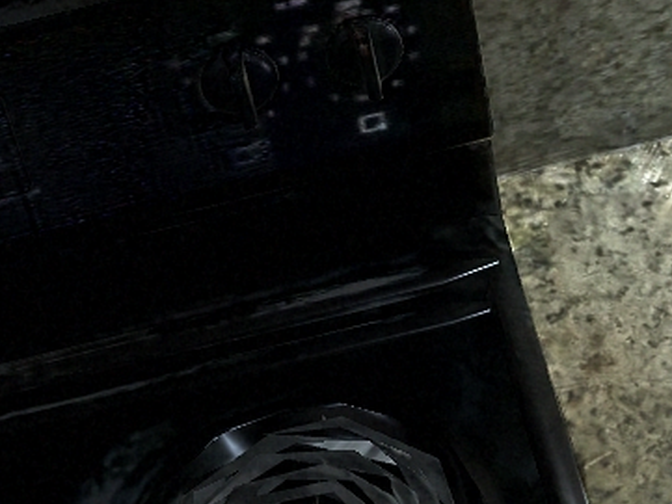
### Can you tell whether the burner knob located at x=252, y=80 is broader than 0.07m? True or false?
False

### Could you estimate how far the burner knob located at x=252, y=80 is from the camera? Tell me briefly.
Roughly 1.2m from the viewpoint.

